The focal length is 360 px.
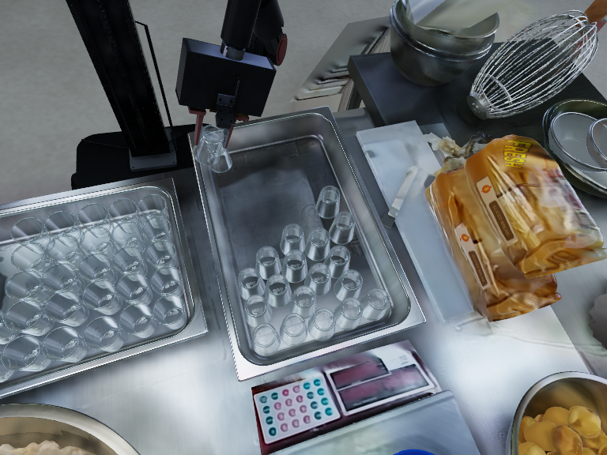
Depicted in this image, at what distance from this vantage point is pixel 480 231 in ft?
2.316

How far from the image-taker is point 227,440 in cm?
57.8

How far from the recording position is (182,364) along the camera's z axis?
62.3 cm

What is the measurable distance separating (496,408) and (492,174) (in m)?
0.429

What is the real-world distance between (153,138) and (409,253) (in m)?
1.058

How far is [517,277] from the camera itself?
25.94 inches

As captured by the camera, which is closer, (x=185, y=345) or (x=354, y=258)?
(x=185, y=345)

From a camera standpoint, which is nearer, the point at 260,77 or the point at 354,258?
the point at 260,77

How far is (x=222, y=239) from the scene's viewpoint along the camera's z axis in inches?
28.64

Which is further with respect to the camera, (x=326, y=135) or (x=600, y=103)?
(x=600, y=103)

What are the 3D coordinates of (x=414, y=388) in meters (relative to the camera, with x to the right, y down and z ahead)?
(0.181, 0.262, 0.589)

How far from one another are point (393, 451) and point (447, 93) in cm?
95.6

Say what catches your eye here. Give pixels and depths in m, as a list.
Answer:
- clear cup [213, 152]: 0.663 m
- bagged bread loaf [545, 238]: 0.577 m
- large wire whisk [483, 107]: 0.950 m
- white handled knife [411, 175]: 0.859 m
- white cutting board [385, 158]: 0.897 m

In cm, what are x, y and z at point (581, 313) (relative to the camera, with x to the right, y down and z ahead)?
(59.5, 18.5, 77.3)

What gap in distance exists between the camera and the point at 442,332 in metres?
0.713

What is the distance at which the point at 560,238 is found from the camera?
0.579 metres

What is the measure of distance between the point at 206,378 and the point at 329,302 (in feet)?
0.834

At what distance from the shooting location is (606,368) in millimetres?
721
